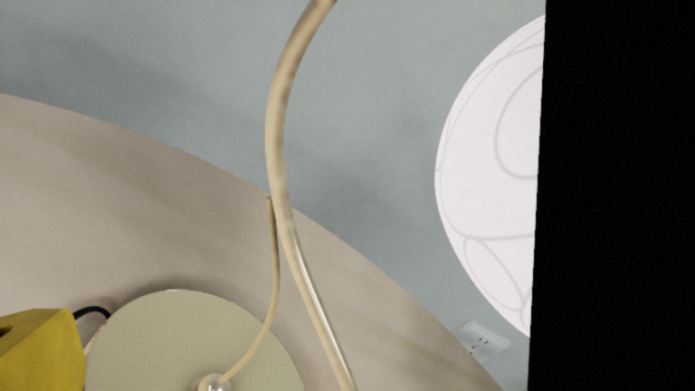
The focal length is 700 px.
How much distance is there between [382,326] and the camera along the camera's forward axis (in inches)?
23.46

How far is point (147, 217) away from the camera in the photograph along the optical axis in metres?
0.518

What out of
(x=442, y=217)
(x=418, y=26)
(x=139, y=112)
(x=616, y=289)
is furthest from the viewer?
(x=139, y=112)

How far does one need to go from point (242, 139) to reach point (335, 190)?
0.502 feet

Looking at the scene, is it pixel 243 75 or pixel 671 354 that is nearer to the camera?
pixel 671 354

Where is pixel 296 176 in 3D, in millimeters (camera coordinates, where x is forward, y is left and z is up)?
(1012, 74, 27)

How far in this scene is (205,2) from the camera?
0.841 m

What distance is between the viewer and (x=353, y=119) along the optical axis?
93.3cm

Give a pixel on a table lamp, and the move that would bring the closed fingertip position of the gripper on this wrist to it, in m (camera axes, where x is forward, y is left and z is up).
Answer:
(252, 360), offset (0.353, 0.059, -0.087)

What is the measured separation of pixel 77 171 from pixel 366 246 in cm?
63.5

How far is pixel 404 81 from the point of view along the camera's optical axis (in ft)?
2.904

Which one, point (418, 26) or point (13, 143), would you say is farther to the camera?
point (418, 26)

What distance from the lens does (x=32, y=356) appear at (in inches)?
3.72

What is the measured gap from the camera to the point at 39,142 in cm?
50.2

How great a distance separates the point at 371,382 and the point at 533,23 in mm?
364

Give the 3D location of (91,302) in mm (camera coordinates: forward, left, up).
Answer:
(452, 164, -69)

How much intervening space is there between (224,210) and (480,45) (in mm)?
420

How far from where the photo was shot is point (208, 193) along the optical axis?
57.0 centimetres
